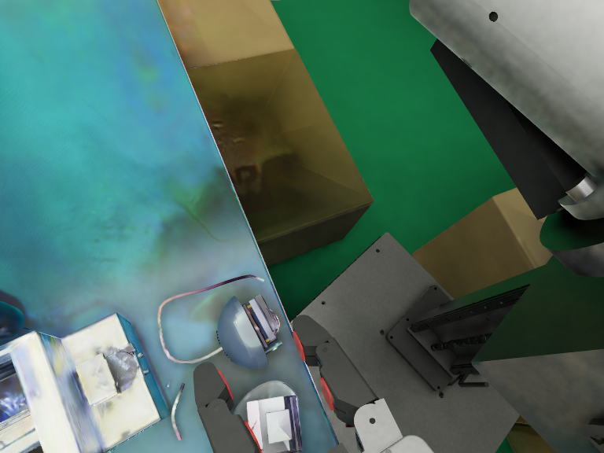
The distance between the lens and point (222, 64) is 125.6 cm.
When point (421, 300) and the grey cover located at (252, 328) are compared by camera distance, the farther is point (421, 300).
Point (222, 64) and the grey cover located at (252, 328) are 101.1 cm apart.
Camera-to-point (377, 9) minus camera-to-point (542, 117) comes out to 177.5 cm.
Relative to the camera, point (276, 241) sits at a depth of 114.0 cm.
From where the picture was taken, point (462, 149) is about 173.0 cm away.
